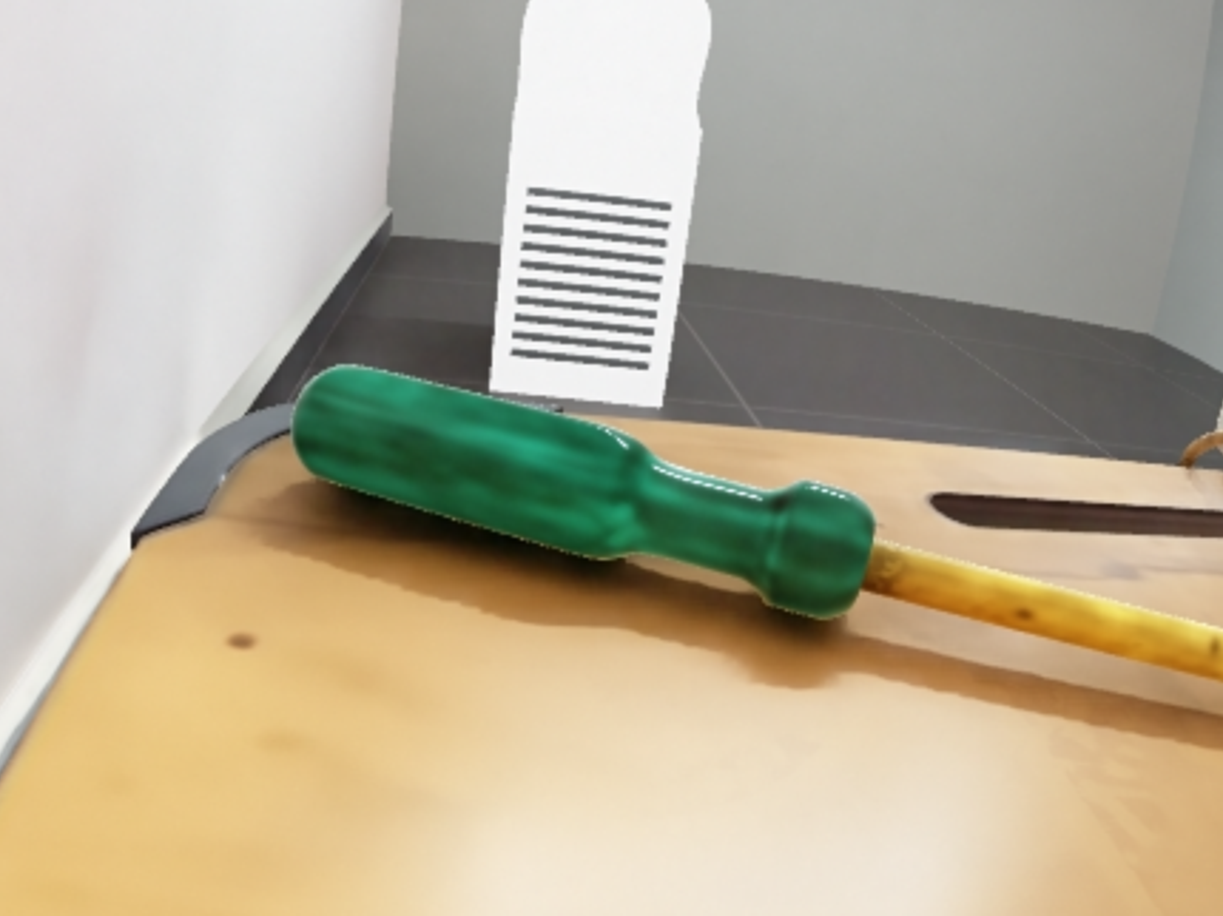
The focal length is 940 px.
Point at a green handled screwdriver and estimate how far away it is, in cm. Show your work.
Pixel: (393, 439)
Opposite edges: (292, 410), (867, 563)
Span in pixels = sqrt((867 - 292)^2 + (563 - 410)^2) = 595 px
Actual span: about 9.8 cm
Depth = focal length * actual span / span in pixels = 940 * 9.8 / 595 = 15.5 cm
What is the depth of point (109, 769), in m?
0.098
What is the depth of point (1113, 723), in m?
0.123
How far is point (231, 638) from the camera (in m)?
0.126
